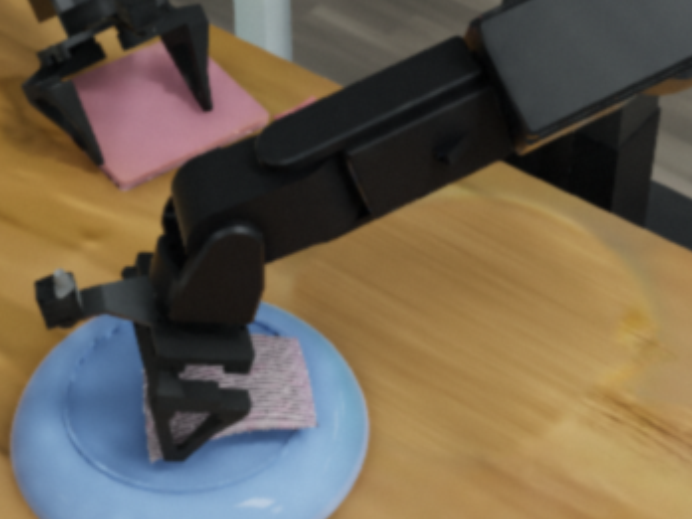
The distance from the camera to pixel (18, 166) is 1.6 meters.
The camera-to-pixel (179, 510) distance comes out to 1.3 meters.
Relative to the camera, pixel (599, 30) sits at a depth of 1.2 meters.
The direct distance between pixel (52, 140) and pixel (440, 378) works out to 0.4 meters.
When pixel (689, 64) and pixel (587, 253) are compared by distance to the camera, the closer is pixel (689, 64).
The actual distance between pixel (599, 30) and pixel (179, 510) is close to 0.4 meters.
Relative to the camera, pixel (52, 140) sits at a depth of 1.7 meters.
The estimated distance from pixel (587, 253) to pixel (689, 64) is 0.4 meters.
